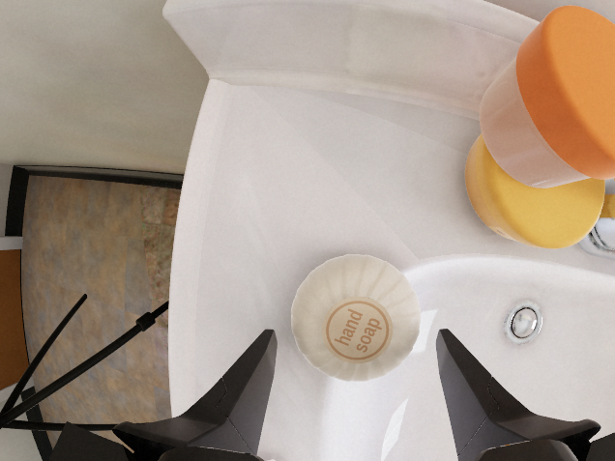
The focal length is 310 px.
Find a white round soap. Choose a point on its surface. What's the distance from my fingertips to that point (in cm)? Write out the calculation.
Where the fingertips would meet: at (356, 338), depth ≈ 13.3 cm
White round soap: at (359, 333), depth ≈ 12.5 cm
Forward = object depth - fingertip depth = 12.5 - 13.3 = -0.8 cm
Right of the fingertips ≈ 0.1 cm
Down from the fingertips ≈ -0.4 cm
Total distance = √(forward² + right² + down²) = √((-0.8)² + 0.1² + (-0.4)²) = 0.9 cm
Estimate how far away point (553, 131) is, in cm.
6.7
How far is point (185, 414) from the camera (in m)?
0.080
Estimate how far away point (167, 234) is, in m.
1.003
